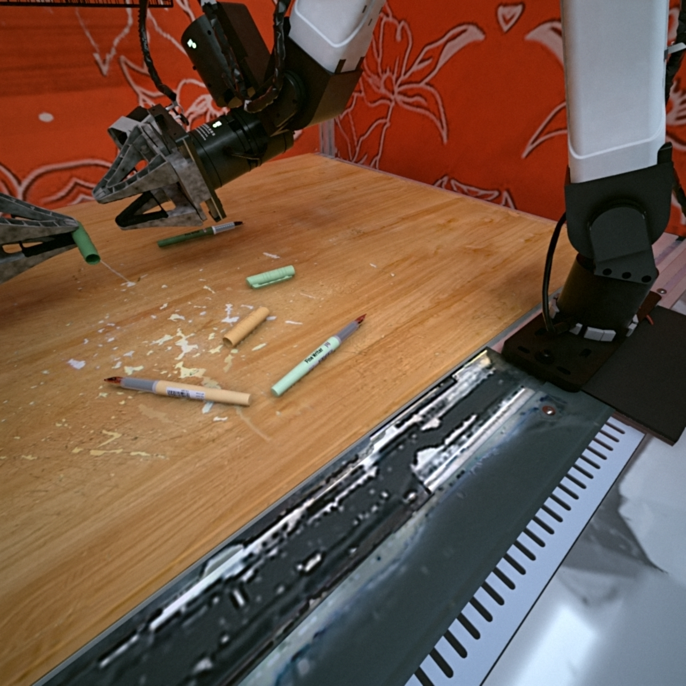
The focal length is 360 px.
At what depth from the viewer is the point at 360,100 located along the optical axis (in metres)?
0.841

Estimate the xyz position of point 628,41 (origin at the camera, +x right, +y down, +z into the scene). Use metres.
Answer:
(0.175, -0.185, 0.224)

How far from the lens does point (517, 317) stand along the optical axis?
1.230ft

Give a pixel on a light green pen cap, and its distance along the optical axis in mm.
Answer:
(252, 283), 421 mm

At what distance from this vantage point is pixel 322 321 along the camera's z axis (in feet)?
1.235

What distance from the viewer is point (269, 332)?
0.364 m

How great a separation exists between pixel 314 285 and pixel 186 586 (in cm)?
31.0

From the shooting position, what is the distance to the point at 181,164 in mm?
336

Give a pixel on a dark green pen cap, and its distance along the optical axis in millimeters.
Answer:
(79, 240), 347 millimeters

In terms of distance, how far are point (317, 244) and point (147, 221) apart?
218 mm

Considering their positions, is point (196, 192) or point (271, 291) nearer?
point (196, 192)

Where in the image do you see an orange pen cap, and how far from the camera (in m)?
[250,326], 0.356 m

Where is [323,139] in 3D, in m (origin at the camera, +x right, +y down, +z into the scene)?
(-0.049, -0.526, 0.944)

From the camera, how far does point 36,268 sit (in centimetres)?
47.6

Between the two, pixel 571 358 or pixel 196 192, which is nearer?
pixel 571 358

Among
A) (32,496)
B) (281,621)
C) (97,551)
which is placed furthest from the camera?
(32,496)

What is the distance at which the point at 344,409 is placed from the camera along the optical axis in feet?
0.943

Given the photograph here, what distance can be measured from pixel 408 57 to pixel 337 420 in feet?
2.510

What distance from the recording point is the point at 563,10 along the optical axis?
0.780ft

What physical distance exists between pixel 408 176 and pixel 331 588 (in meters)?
0.830
